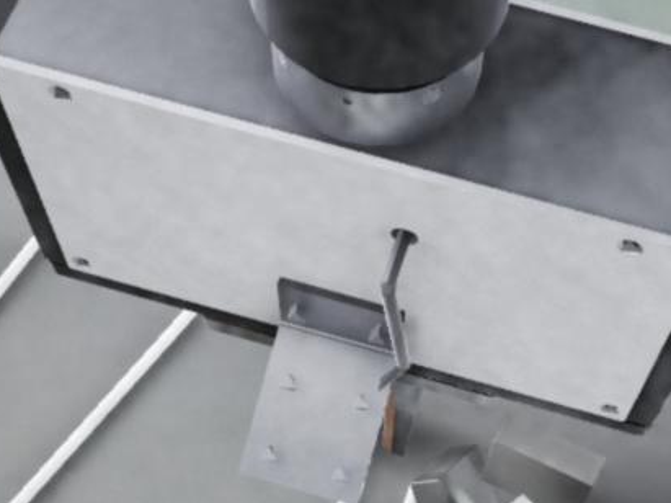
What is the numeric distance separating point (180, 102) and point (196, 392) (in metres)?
0.184

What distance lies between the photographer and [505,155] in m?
0.227

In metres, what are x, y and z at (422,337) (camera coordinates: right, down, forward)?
(0.018, 0.018, 0.279)

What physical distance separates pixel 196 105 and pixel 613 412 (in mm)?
115

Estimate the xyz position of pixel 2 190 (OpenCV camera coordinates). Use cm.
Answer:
(-10.8, -2.0, 43.8)

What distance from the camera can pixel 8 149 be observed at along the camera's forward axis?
26.3 cm

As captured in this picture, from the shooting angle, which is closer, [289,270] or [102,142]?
[102,142]

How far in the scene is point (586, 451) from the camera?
34.8 centimetres

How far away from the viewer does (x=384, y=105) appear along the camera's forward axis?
21.7 centimetres

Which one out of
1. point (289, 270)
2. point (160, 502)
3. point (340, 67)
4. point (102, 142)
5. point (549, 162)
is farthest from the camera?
point (160, 502)

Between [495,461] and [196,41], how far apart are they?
0.544 feet

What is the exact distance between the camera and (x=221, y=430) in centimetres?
39.7

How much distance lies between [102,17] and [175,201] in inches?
1.52

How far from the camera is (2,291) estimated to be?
1.370 ft

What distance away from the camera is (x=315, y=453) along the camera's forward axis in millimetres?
284

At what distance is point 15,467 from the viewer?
0.392 m

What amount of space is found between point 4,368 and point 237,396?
0.234ft

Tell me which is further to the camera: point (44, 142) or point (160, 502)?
point (160, 502)

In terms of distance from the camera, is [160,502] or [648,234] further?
[160,502]

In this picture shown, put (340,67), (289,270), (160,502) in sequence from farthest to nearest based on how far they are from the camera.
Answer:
(160,502) → (289,270) → (340,67)

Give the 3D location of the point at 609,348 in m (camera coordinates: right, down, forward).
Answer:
(0.054, 0.019, 0.257)

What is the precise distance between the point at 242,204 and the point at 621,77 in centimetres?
7.5

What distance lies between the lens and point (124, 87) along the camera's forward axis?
0.768ft
